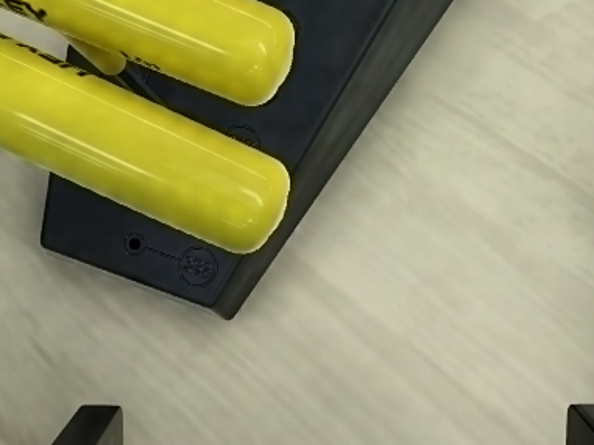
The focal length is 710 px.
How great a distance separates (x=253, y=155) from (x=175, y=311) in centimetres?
11.4

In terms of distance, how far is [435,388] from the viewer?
189 mm

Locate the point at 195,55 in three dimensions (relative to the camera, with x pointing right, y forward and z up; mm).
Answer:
(-12, 86, 20)

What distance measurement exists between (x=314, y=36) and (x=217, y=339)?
0.277 feet

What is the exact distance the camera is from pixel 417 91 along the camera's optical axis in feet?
0.67

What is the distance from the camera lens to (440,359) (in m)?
0.19

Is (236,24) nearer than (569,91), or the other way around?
(236,24)

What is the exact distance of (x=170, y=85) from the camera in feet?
0.60

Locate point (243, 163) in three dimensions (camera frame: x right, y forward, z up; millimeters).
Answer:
(-7, 90, 8)

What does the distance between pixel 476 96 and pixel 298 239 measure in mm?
66

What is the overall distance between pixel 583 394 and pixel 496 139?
0.235ft

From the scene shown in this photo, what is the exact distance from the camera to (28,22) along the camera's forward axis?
0.21 meters

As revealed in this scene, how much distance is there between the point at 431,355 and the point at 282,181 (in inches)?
4.47

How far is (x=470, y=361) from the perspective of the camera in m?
0.19

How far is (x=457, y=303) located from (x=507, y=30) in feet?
0.27

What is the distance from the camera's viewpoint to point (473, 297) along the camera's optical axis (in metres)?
0.19

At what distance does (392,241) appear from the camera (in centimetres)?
19.7

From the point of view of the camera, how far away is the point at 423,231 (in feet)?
0.65

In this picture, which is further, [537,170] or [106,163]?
[537,170]

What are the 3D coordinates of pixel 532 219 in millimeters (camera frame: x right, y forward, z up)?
(65, 196, 1)
